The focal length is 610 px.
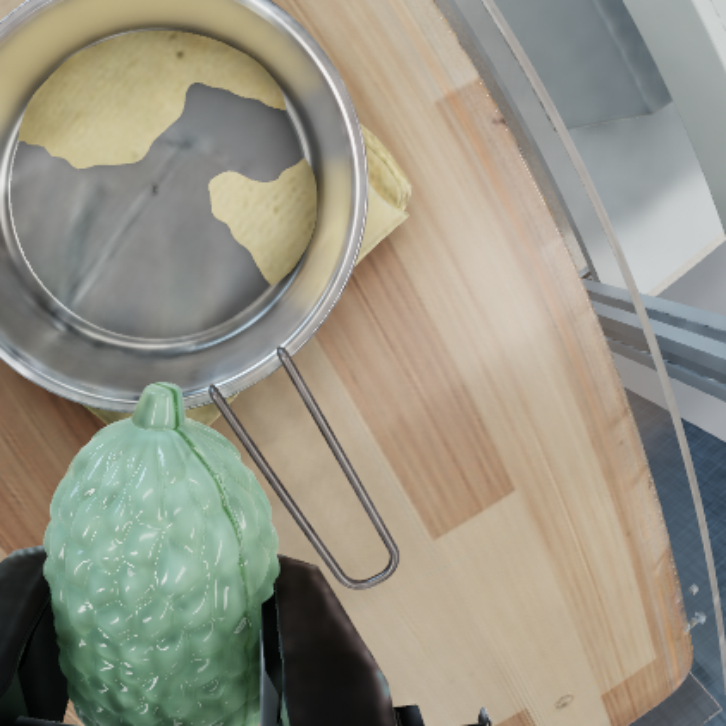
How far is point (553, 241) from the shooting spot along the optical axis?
171 mm

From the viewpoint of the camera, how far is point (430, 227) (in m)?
0.162

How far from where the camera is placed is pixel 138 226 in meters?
0.140

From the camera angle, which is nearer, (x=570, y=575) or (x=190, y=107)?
(x=190, y=107)

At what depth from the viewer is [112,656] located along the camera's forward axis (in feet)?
0.260

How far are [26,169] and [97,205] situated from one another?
0.022 meters

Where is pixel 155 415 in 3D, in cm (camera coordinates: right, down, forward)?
(-3.1, 0.8, 8.6)

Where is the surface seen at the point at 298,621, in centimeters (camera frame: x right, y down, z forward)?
(-0.8, 3.9, 8.6)

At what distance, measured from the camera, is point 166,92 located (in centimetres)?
13.3

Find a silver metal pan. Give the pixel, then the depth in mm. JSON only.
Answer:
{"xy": [193, 308], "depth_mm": 149}

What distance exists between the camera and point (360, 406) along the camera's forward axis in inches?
6.74

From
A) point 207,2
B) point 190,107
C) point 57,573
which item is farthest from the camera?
point 190,107

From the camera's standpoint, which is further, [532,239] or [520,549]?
[520,549]

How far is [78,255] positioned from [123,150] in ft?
0.096

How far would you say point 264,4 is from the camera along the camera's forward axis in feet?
0.356

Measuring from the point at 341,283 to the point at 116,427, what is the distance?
0.191ft

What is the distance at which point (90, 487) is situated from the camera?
8.1cm

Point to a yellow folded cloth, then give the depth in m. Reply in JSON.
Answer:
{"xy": [74, 105], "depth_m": 0.128}

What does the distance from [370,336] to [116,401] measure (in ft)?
0.235
